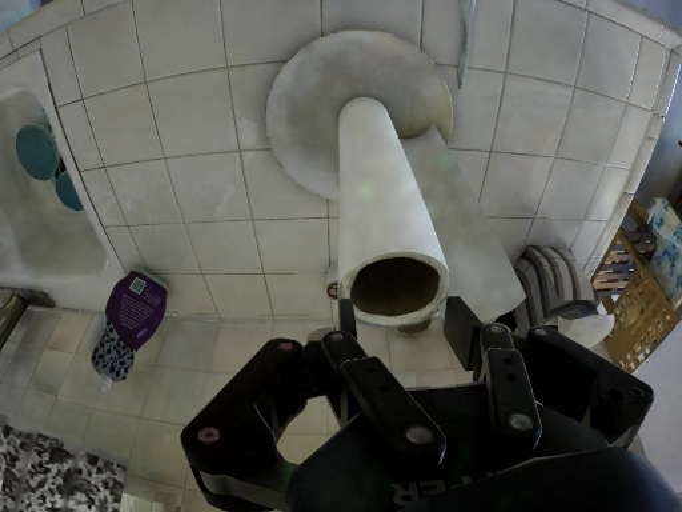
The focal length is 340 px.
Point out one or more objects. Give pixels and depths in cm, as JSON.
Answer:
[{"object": "teal bowl", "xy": [31, 154], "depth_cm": 55.6}, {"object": "purple bottle", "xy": [120, 335], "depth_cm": 45.2}, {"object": "large plate", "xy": [324, 84], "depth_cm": 35.5}, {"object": "white paper roll", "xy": [442, 244], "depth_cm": 25.5}]

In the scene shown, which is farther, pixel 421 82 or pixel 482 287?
pixel 421 82

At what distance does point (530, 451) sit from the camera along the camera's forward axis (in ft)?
0.201

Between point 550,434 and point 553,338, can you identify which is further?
point 553,338

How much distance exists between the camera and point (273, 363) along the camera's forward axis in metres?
0.103

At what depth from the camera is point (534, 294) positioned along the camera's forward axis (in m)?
0.491

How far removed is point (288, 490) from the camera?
62 millimetres

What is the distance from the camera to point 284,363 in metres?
0.105

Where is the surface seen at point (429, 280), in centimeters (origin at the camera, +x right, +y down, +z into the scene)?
(5.1, 1.4, 19.2)

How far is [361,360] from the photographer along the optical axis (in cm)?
9.5

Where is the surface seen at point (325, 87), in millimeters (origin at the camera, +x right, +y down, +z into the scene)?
(-18, -193, 358)

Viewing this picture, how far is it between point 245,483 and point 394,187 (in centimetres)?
17.7

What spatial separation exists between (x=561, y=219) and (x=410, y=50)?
0.383 m

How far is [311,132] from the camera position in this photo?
39.5cm

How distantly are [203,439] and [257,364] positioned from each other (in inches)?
1.40

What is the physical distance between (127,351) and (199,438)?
49.4 cm

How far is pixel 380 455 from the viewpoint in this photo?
0.223ft

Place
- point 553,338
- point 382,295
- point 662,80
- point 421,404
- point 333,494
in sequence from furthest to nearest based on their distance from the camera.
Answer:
point 662,80 > point 382,295 > point 553,338 > point 421,404 > point 333,494
